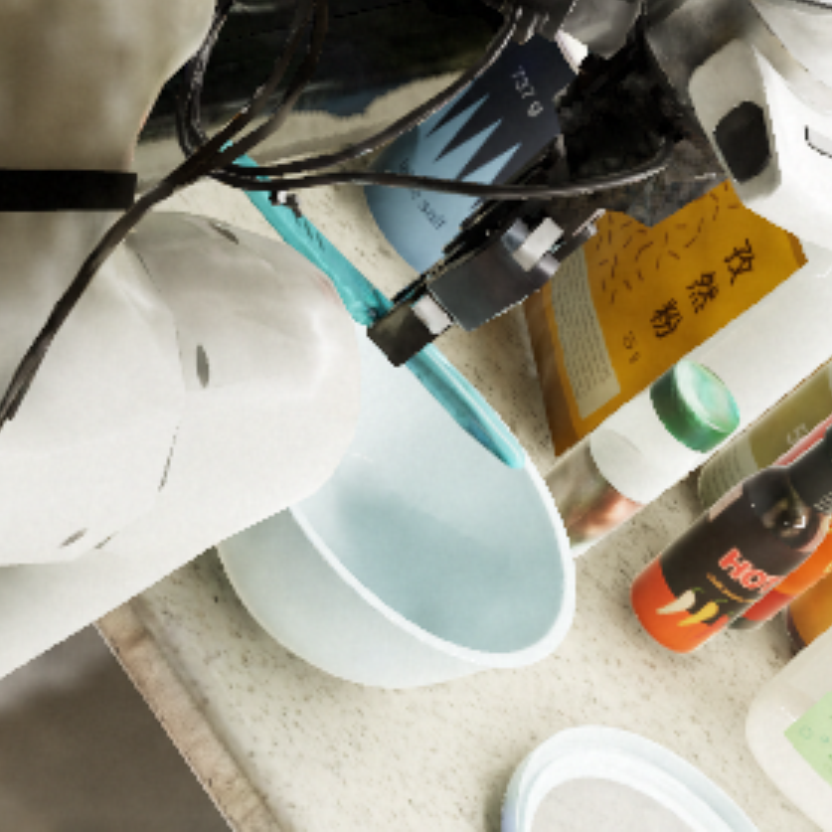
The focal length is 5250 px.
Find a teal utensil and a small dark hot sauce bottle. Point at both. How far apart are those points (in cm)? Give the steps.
Teal utensil: at (484, 427), depth ~ 220.8 cm
Small dark hot sauce bottle: at (767, 541), depth ~ 239.9 cm
Difference in the image plane ~ 15.8 cm
Depth difference = 239.9 - 220.8 = 19.1 cm
Total distance = sqrt(difference in the image plane**2 + depth difference**2) = sqrt(15.8**2 + 19.1**2) = 24.8 cm
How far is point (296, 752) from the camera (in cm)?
220.7
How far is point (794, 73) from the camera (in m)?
2.088
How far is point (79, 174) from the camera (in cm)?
161.2
